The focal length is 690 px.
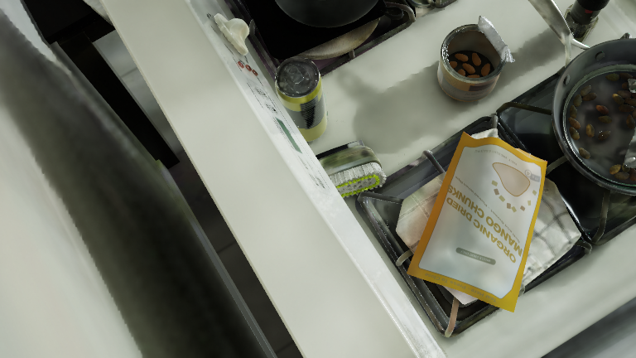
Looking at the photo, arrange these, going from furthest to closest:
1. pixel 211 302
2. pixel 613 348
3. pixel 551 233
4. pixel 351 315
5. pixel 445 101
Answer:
pixel 211 302 → pixel 445 101 → pixel 551 233 → pixel 613 348 → pixel 351 315

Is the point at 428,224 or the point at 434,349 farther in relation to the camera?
the point at 428,224

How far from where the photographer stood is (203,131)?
651 mm

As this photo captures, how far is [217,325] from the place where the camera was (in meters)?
1.216

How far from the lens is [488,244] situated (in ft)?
2.569

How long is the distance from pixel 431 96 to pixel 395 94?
1.97 inches

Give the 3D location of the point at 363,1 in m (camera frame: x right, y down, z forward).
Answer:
(0.058, -0.227, 0.875)

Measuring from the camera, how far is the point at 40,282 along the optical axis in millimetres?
497

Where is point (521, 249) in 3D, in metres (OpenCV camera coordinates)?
(0.235, 0.081, 0.793)

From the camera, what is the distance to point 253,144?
642mm

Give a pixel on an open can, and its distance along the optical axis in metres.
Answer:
(486, 44), 0.928 metres

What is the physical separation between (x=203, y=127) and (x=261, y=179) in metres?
0.078

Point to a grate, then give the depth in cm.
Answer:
(368,194), 86.8 cm

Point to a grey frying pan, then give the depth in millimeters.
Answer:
(546,10), 855 millimeters

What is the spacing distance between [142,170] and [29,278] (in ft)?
3.426

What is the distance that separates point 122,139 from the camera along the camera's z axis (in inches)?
59.06

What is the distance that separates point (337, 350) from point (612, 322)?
2.045 ft

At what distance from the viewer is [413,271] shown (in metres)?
0.817

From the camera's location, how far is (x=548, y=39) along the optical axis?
0.960 meters

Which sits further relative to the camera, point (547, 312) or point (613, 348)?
point (547, 312)
